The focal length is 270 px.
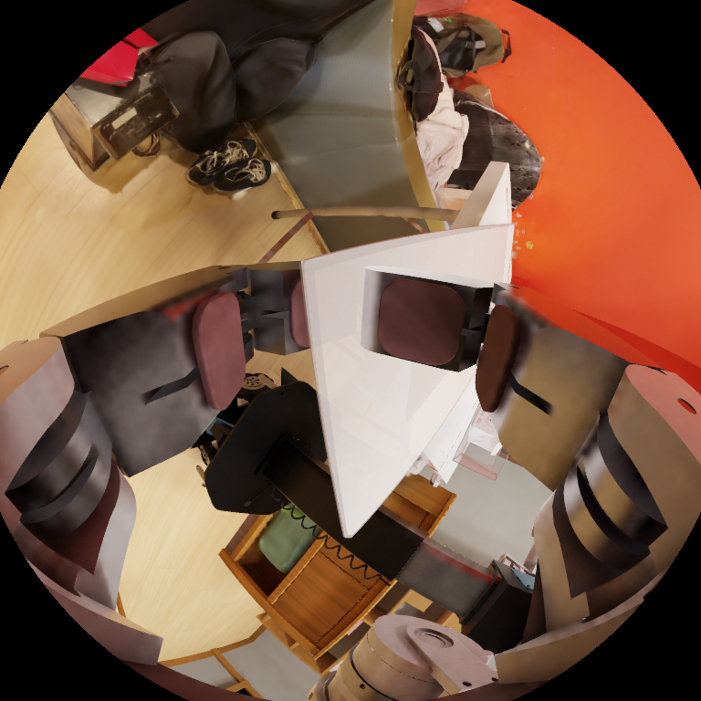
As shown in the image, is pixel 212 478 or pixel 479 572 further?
pixel 212 478

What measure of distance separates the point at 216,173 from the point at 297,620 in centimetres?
174.3

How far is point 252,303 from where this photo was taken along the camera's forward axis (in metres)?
0.094

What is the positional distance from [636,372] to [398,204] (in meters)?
0.729

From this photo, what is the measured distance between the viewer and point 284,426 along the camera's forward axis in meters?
0.793

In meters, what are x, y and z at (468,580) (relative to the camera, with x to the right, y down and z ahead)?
(0.272, 0.528, 0.407)

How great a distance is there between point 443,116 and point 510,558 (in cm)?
164.7

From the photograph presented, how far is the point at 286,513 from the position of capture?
1.126 metres

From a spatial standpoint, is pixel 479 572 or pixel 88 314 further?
pixel 479 572

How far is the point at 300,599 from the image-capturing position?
827 millimetres

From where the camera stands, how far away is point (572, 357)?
4.1 cm

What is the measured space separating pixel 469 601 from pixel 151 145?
1348mm

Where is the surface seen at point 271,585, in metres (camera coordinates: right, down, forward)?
(-0.443, 1.319, 1.033)

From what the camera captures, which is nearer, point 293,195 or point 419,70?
point 419,70

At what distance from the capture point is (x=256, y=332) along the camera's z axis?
3.98 inches

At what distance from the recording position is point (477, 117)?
25.30 inches

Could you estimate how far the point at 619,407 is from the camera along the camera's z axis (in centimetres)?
2.5
